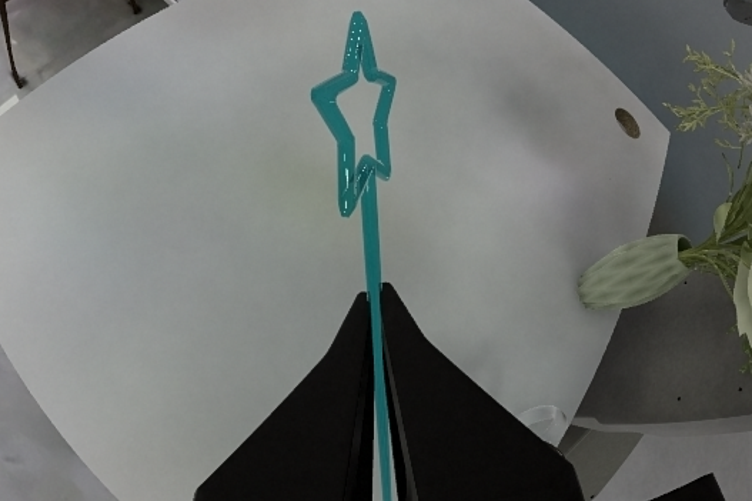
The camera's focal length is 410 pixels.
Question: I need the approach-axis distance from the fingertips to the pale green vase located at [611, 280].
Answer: Close to 5.9 inches.

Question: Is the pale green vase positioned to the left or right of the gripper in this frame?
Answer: I'd say right.

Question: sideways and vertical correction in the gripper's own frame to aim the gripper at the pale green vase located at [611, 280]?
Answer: It's 8.5 inches to the right and 5.5 inches down in the gripper's frame.

